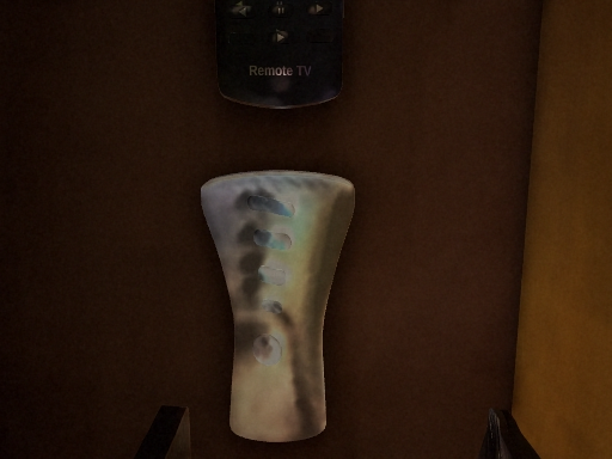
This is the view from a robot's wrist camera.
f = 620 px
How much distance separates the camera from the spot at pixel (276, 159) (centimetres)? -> 27 cm
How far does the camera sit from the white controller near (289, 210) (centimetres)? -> 26 cm
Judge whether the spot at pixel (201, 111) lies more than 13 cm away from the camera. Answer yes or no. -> yes
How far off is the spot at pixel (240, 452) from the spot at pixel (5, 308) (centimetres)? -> 13 cm
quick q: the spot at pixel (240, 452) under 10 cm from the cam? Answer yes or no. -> no
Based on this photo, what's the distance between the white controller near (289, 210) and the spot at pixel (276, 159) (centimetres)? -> 3 cm
